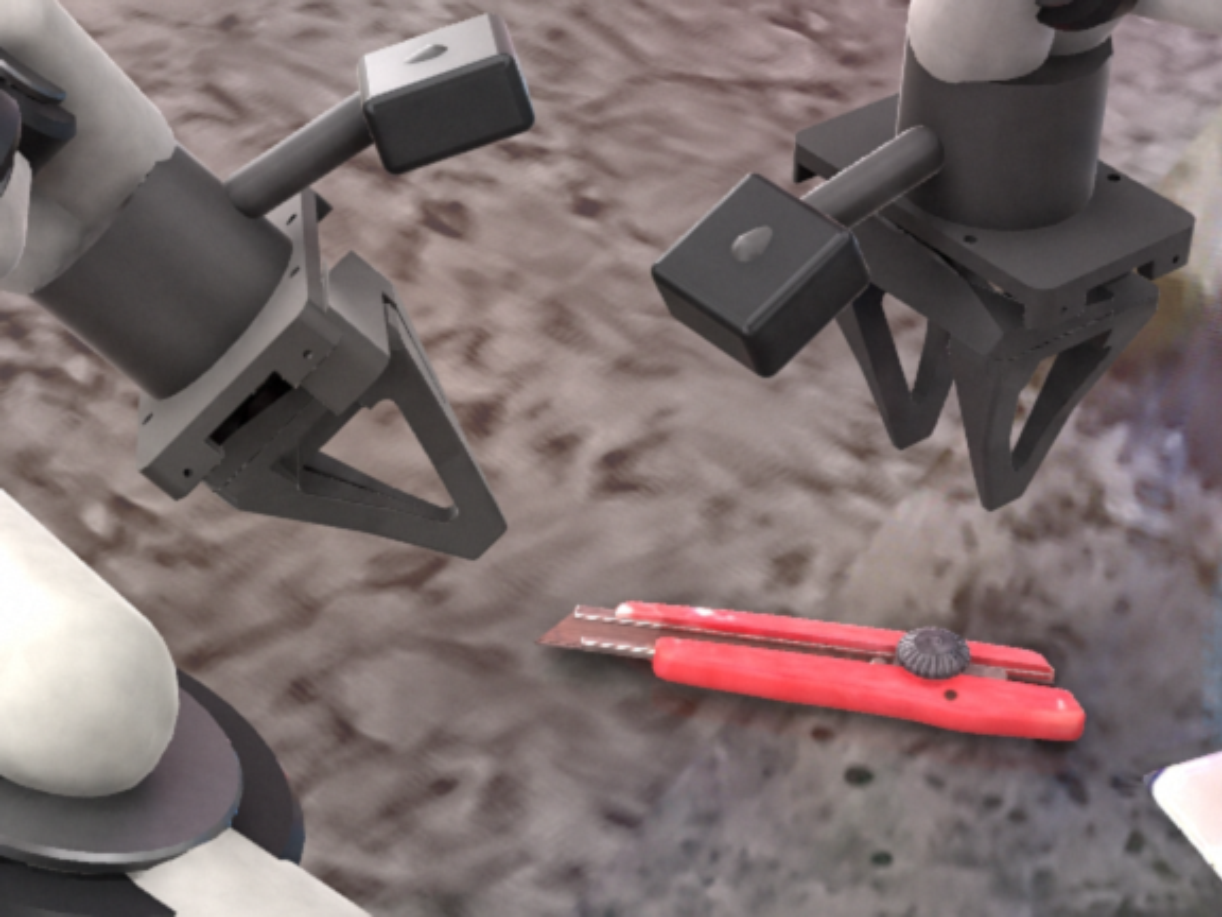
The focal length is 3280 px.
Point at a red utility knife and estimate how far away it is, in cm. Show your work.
Pixel: (775, 656)
Endpoints: (571, 614), (1075, 701)
Apparent size = √((1075 − 571)² + (701 − 614)²) = 511 px
Real size ≈ 15.5 cm
Depth = focal length × real size / apparent size = 3280 × 15.5 / 511 = 99.5 cm
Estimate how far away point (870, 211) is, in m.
0.878
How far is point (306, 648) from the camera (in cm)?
99.2
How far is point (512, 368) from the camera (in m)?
1.123
